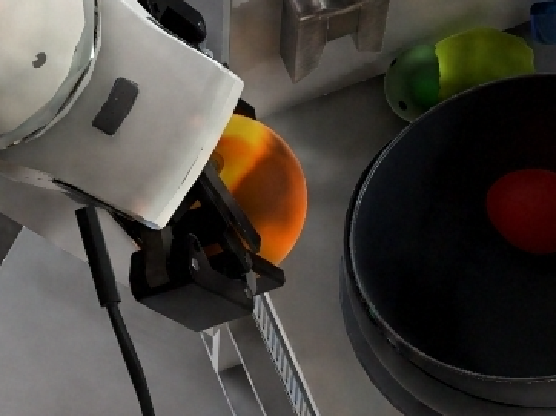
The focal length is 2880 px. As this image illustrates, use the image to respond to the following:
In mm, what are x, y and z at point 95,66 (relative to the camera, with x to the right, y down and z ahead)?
(-65, -51, 1035)

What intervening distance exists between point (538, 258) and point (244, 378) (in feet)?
1.34

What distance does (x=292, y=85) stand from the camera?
1364 millimetres

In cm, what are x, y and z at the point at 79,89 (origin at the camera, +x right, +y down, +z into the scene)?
(-7.1, -4.2, 103.3)

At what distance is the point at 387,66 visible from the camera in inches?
54.75

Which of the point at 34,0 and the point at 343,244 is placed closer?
the point at 34,0

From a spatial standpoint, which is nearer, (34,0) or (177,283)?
(34,0)

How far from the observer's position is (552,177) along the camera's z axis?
133.7 cm

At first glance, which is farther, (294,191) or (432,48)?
(432,48)

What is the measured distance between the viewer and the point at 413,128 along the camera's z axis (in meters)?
1.34

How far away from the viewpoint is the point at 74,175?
1.03 m

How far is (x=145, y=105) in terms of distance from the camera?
40.52 inches

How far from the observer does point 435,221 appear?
1360 mm

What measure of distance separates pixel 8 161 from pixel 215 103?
0.08 m

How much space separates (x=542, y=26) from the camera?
4.460 ft

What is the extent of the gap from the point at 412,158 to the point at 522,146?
0.06m

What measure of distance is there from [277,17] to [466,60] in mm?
117
